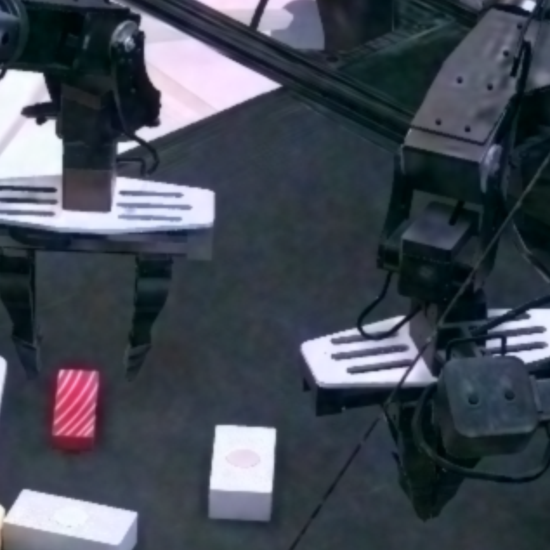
- need distance the spot at pixel (42, 455) to the spot at pixel (11, 451)
(A) 9 cm
(B) 20 cm
(C) 4 cm
(D) 2 cm
- D
- Need depth of the spot at pixel (51, 462) from the camera.
(A) 131 cm
(B) 240 cm
(C) 443 cm
- B
- How far off is the spot at pixel (16, 32) from whoever took this picture?
(A) 137 cm
(B) 222 cm
- B
- distance from camera to the spot at pixel (450, 398)?
(A) 674 cm
(B) 378 cm
(C) 211 cm
(D) 118 cm
- C
- Tell me the distance from the viewpoint to the spot at pixel (420, 413).
(A) 405 cm
(B) 212 cm
- B
- Does the spot at pixel (11, 451) lie beyond 500 cm of the camera?
(A) No
(B) Yes
- A
- What distance is the spot at pixel (497, 80) from the camera at?
(A) 216 cm
(B) 114 cm
- A
